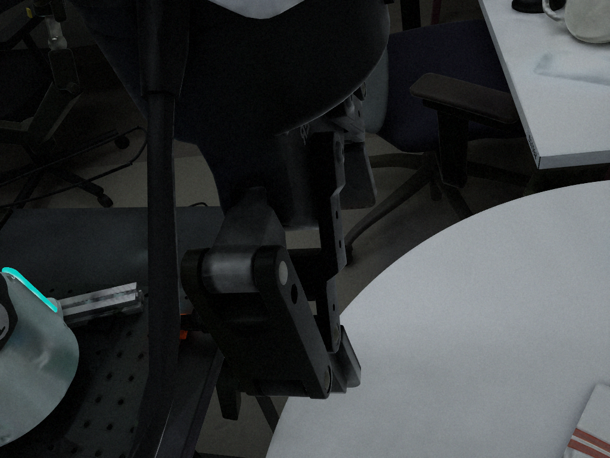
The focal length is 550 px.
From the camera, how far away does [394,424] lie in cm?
57.1

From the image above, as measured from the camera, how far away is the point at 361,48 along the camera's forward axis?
131 millimetres

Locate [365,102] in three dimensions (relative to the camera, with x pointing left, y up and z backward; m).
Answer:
(-0.134, 0.279, -1.227)

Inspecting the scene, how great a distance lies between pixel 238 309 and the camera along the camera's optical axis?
14.1 cm

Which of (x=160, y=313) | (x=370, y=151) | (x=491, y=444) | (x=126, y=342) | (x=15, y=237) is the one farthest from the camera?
(x=370, y=151)

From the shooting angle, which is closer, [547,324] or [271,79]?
[271,79]

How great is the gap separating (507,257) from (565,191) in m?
0.141

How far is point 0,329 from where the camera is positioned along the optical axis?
46.7 cm

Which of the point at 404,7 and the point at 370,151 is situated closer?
the point at 404,7

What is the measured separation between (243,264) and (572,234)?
66.3cm

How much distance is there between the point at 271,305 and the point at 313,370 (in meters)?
0.029

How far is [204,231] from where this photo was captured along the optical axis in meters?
0.701

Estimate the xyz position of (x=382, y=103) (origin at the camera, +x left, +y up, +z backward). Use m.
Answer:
(-0.168, 0.271, -1.198)

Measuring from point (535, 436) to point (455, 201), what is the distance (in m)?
1.088

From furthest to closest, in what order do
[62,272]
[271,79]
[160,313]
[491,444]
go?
[62,272], [491,444], [271,79], [160,313]

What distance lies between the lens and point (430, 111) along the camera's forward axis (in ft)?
4.262

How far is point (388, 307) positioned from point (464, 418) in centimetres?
15.8

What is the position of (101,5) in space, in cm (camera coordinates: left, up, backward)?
(4.1, 4.5, -11.2)

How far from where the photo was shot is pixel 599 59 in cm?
93.1

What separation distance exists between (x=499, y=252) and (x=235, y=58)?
63.6cm

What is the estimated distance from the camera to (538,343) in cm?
60.2

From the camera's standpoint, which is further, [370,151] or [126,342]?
[370,151]

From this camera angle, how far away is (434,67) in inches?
56.60
